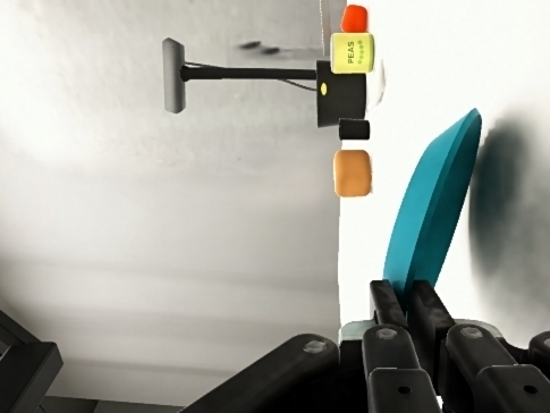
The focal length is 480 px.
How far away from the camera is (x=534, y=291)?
15.8 cm

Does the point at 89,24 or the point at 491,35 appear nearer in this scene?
the point at 491,35

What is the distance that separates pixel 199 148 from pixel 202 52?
42.5cm

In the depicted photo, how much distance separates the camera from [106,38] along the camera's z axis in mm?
1817

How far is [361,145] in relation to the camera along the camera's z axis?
0.751 m

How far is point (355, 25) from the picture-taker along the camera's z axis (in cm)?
62.3

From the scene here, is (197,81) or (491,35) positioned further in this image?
(197,81)

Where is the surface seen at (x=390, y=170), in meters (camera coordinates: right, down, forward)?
(0.114, -0.035, 0.463)

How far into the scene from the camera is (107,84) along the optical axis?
6.356 feet

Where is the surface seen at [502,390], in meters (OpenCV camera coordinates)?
(0.043, 0.035, 0.086)

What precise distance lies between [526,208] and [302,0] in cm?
165.8

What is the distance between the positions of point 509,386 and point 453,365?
0.097 ft

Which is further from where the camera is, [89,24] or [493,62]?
[89,24]

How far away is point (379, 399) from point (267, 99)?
188.2 centimetres

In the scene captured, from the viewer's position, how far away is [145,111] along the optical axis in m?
1.999

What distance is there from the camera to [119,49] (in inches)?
72.43

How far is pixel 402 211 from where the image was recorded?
0.160 m

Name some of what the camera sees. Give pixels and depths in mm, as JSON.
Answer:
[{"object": "blue dish", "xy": [441, 183], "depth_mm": 146}, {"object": "toy loaf", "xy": [356, 175], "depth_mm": 604}, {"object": "green can", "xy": [362, 52], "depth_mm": 566}]
